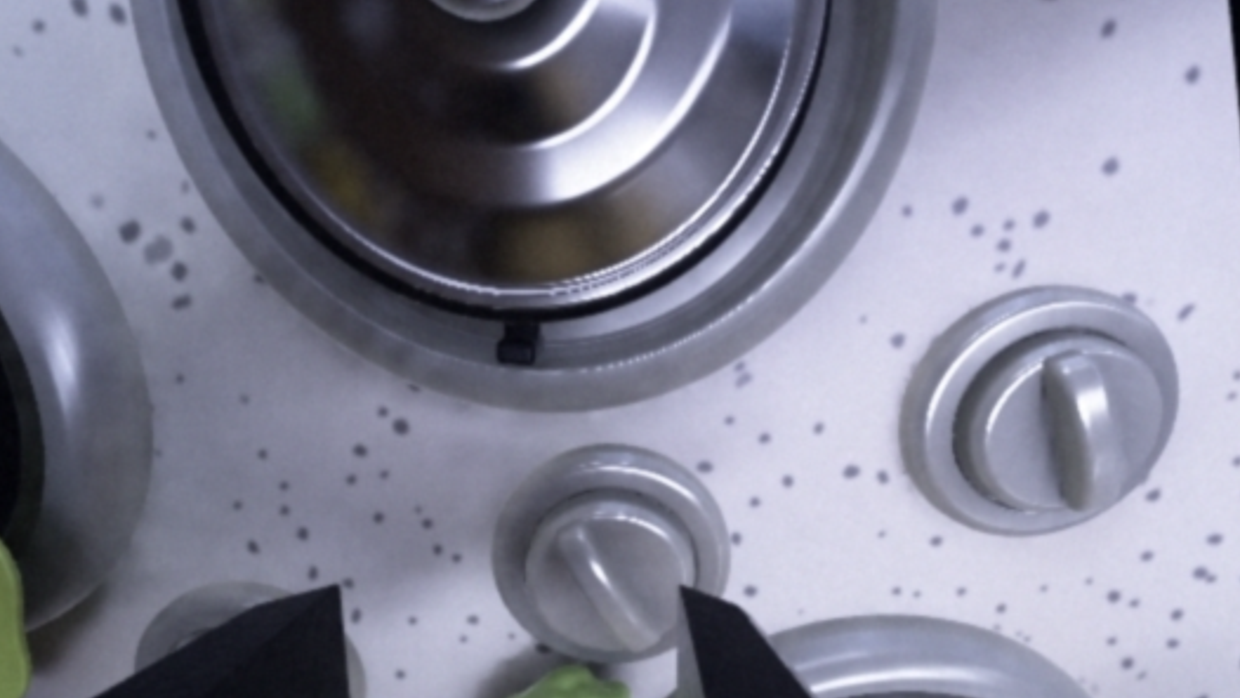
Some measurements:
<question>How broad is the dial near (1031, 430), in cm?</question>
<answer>3.6</answer>
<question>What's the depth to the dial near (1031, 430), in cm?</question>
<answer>9.8</answer>
